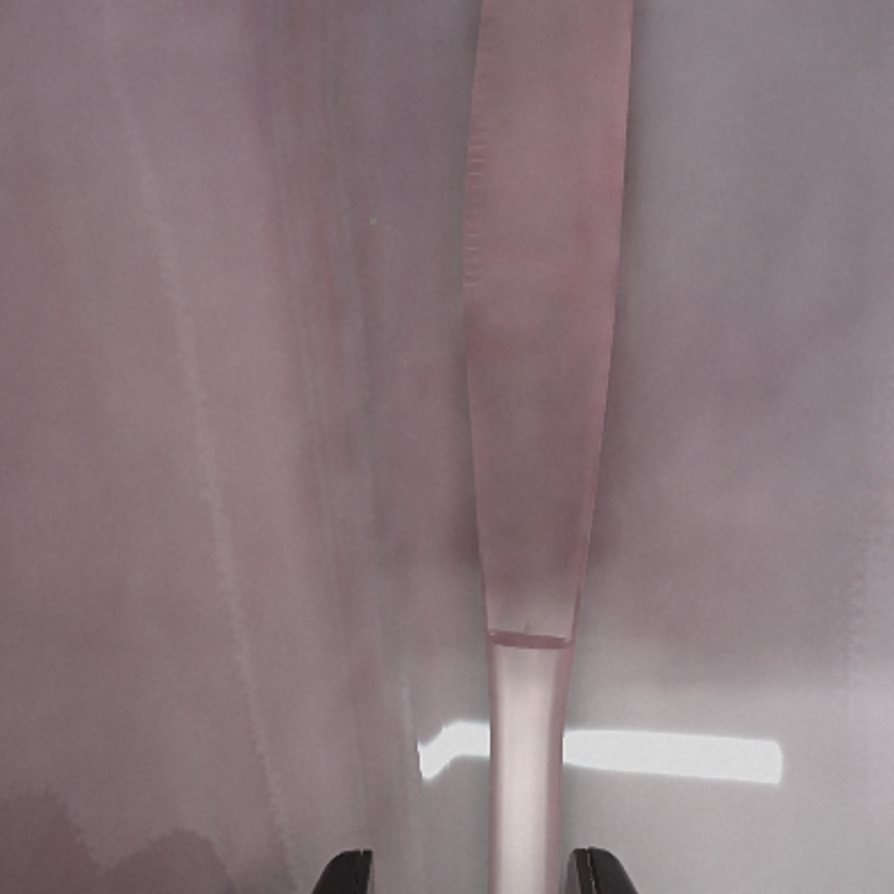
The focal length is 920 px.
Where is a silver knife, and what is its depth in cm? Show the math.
Position in the image: (547, 393)
Opposite edges: (469, 418), (603, 427)
Apparent size = √((603 − 469)² + (427 − 418)²) = 134 px
True size ≈ 1.5 cm
Distance from the camera = focal length × true size ÷ apparent size = 920 × 1.5 ÷ 134 = 10.3 cm
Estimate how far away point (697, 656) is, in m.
0.112
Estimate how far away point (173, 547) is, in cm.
7.6
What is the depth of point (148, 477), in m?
0.073
